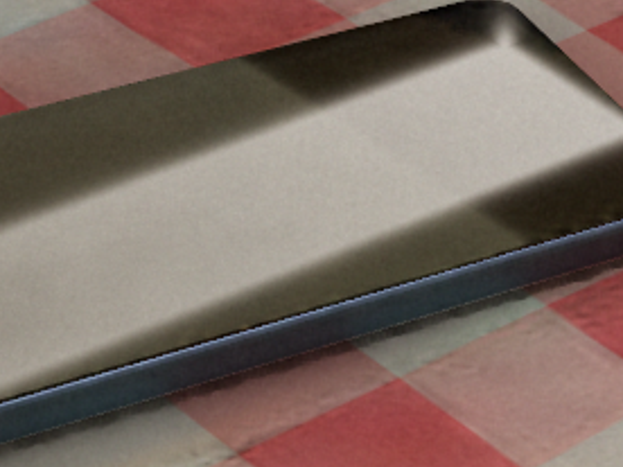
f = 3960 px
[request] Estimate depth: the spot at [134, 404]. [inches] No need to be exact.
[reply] 23
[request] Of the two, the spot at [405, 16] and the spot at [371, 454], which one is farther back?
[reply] spot at [405, 16]
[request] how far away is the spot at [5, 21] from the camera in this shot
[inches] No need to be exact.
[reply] 27
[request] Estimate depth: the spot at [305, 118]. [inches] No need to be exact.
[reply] 25
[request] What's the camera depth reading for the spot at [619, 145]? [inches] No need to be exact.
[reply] 25
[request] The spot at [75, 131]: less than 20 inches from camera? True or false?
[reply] false
